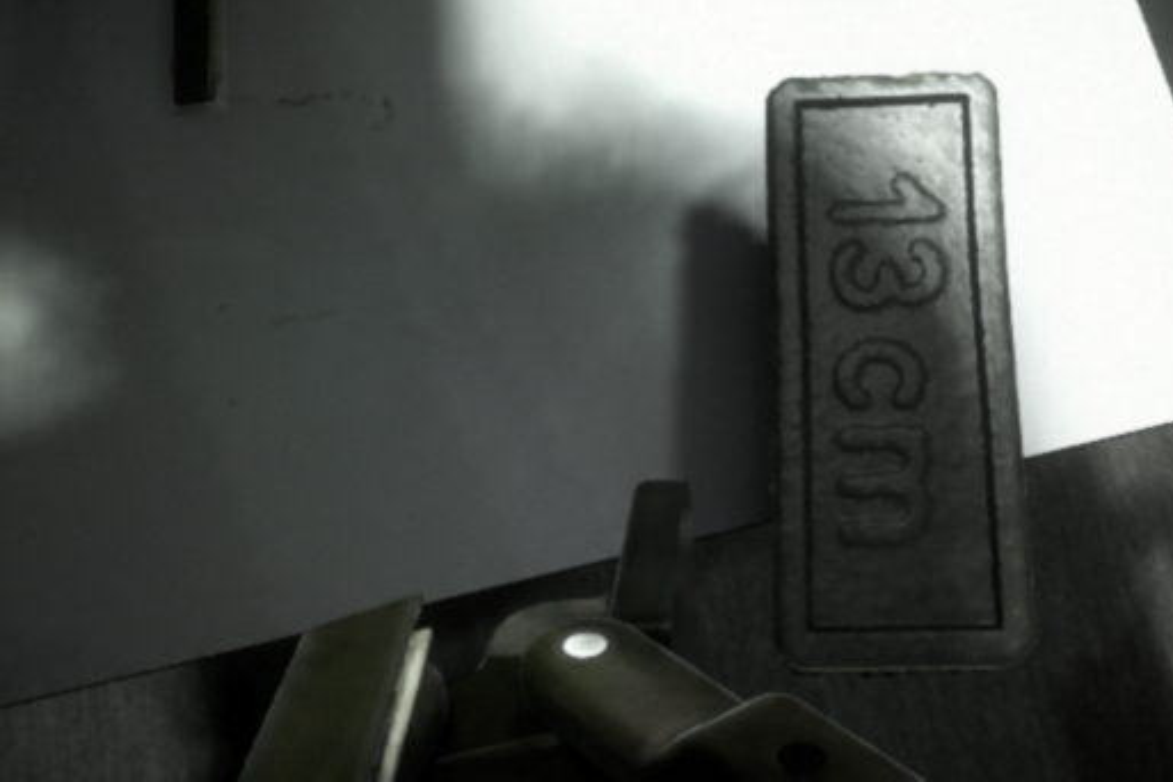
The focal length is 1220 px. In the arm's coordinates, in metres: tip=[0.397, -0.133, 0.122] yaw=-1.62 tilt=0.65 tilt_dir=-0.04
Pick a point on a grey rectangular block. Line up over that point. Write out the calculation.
Grey rectangular block: at (908, 479)
Spot straight below the gripper: (947, 571)
Offset right in the picture ≈ -0.007 m
Offset up in the picture ≈ 0.019 m
Picture right, in the arm's axes = (cos(yaw), sin(yaw)) = (cos(-1.62), sin(-1.62)) = (-0.049, -0.999)
Picture up, in the arm's axes = (-sin(yaw), cos(yaw)) = (0.999, -0.049)
Move = offset right × picture right + offset up × picture up = -0.007 × (-0.049, -0.999) + 0.019 × (0.999, -0.049) = (0.019, 0.006) m
Goal = tip + move = (0.397, -0.133) + (0.019, 0.006) = (0.416, -0.127) m
Distance to move = √(0.019² + 0.006²) = 0.01992 m
Lined up to begin with (within 0.02 m)? 0.01992 < 0.02, so yes
